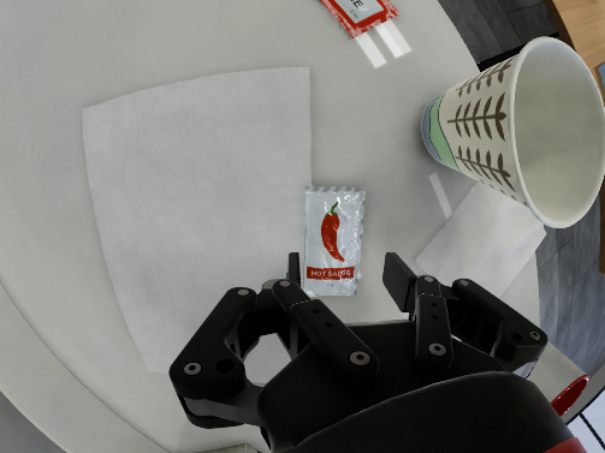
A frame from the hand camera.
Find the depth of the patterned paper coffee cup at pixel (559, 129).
~4.3 in
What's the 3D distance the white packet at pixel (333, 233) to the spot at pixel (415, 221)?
~2.7 in
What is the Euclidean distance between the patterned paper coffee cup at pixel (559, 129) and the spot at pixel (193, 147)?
~9.7 in
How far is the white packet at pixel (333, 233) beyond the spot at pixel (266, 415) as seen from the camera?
~5.5 in
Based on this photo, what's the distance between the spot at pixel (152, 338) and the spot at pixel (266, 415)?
~9.1 in
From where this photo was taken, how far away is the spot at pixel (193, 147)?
~7.2 in
